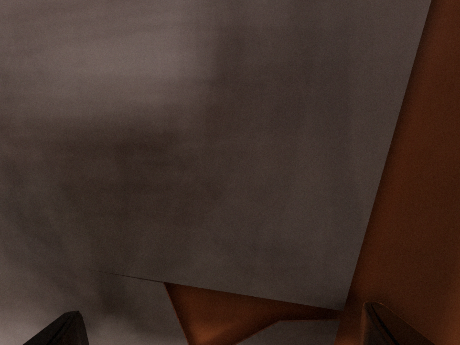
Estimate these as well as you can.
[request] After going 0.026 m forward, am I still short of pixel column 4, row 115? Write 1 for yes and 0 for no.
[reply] 0
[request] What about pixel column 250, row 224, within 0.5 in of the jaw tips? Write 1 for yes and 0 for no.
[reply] 0
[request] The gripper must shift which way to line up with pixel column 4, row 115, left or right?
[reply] I'd say left.
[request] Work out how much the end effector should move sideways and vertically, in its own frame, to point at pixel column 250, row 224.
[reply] You'd move 0.006 m right and 0.023 m up.
